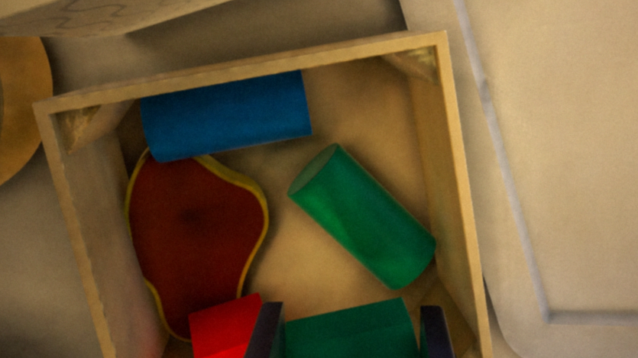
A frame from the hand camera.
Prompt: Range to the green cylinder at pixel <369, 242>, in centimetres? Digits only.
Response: 22.3

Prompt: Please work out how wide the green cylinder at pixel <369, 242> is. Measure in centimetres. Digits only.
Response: 2.8

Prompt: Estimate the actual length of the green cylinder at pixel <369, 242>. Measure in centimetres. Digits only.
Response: 6.3

